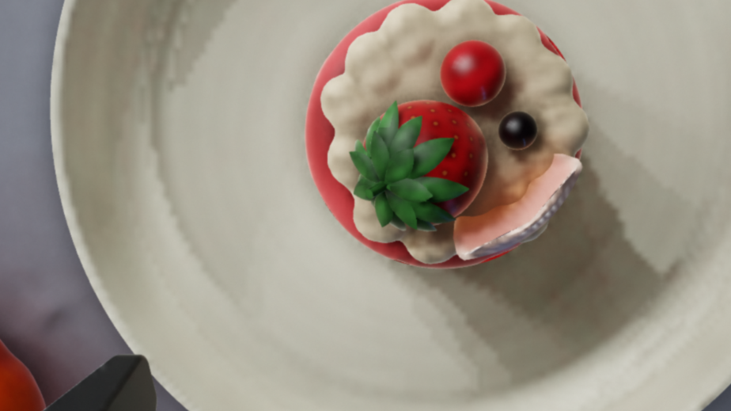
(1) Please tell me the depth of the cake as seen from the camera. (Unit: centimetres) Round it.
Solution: 10 cm
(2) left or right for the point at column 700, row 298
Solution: right
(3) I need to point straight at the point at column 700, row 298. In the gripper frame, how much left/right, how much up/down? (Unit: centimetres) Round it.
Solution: 8 cm right; 4 cm down
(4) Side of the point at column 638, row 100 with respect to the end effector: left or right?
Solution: right
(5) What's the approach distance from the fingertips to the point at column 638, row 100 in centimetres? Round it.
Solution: 10 cm
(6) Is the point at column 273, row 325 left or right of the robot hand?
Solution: left
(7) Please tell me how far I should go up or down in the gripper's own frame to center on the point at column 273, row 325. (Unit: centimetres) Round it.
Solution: 5 cm down
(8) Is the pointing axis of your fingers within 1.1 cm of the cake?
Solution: no
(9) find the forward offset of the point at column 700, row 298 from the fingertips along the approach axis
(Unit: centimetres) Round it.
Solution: 7 cm
